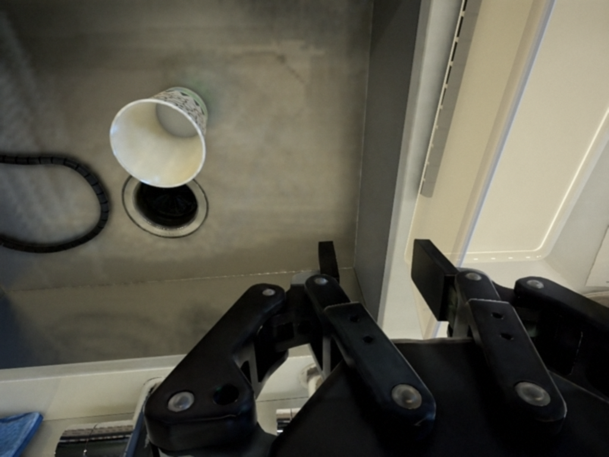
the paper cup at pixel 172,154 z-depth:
40 centimetres
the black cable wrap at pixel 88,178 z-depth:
45 centimetres
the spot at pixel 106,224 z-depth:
50 centimetres
